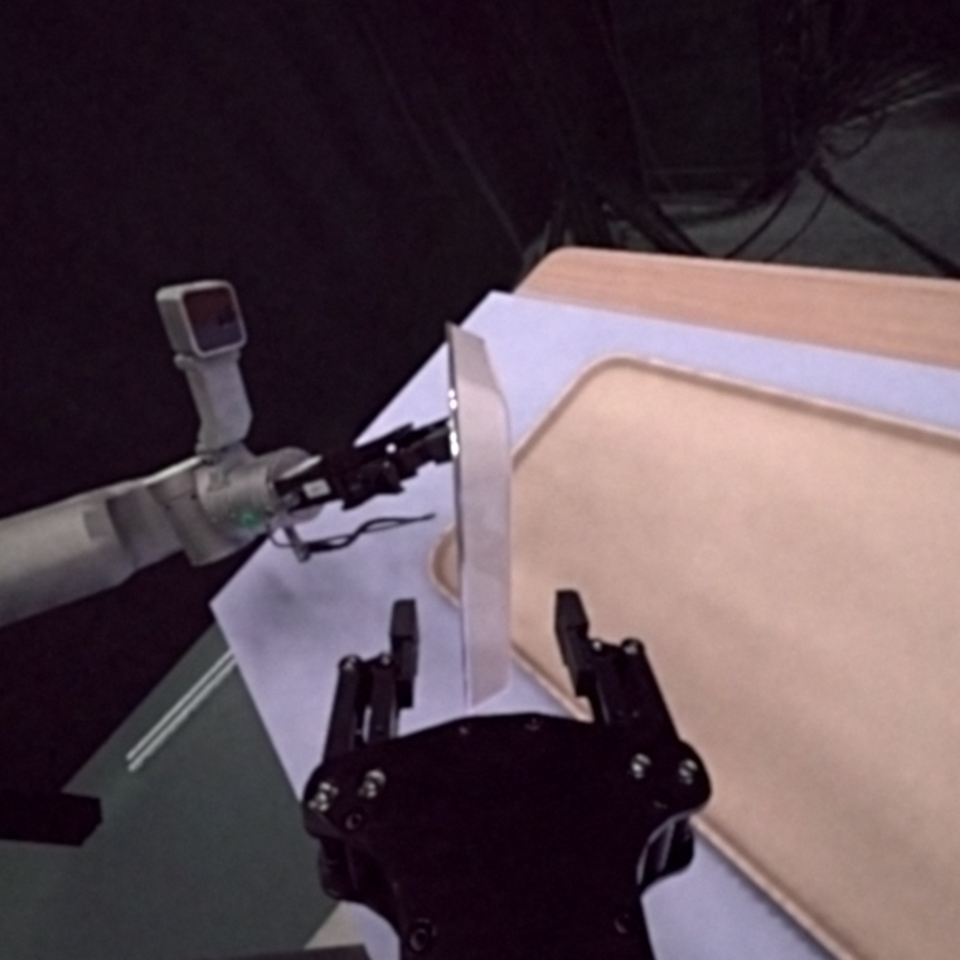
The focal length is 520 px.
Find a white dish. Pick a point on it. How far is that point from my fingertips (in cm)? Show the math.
Where the fingertips would meet: pixel (487, 623), depth ≈ 18.0 cm
White dish: pixel (478, 549), depth ≈ 17.6 cm
Forward = object depth - fingertip depth = 17.6 - 18.0 = -0.4 cm
Right of the fingertips ≈ -0.3 cm
Down from the fingertips ≈ -2.5 cm
Total distance = sqrt(forward^2 + right^2 + down^2) = sqrt((-0.4)^2 + (-0.3)^2 + (-2.5)^2) = 2.5 cm
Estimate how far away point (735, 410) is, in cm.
38.8
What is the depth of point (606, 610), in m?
0.350
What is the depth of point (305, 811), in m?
0.111
